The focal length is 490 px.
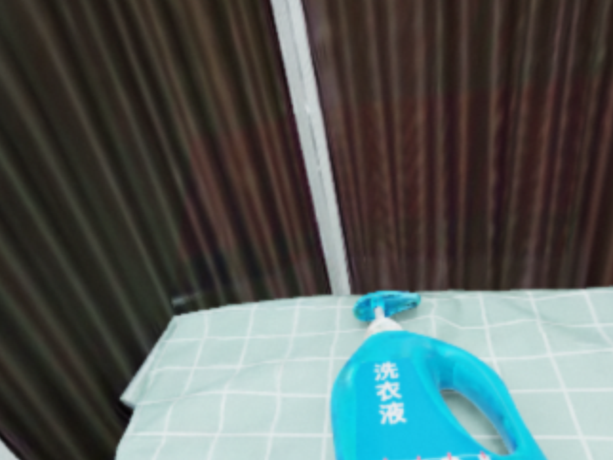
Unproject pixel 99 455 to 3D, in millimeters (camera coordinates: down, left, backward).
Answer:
(280, 256, -593)

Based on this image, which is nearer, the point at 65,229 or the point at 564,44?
the point at 65,229

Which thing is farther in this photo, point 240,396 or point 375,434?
point 240,396

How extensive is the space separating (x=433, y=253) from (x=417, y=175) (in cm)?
13.2

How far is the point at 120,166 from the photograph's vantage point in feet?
1.719

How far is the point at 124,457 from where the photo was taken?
15.97 inches

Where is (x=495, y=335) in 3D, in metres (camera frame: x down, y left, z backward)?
(0.097, -0.172, -0.442)

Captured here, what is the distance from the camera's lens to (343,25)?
2.062 ft

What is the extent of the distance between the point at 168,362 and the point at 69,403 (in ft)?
0.509

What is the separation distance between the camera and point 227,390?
1.420 ft

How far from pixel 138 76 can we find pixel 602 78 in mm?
492

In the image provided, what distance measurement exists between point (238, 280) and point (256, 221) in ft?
0.277

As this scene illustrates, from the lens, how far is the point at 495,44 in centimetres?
57.0

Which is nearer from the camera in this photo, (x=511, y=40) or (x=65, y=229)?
(x=65, y=229)

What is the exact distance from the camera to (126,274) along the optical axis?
1.838ft

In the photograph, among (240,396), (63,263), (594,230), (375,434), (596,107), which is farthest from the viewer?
(594,230)

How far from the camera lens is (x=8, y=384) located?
19.76 inches

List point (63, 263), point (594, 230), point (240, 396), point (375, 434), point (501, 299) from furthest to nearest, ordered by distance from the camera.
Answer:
point (594, 230) → point (63, 263) → point (501, 299) → point (240, 396) → point (375, 434)

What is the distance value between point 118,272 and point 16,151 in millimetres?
162

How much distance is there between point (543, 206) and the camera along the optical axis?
0.644 meters

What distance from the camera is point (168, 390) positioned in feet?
1.507

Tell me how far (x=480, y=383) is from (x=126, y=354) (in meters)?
0.416

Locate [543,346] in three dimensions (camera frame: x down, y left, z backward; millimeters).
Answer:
(102, -205, -420)
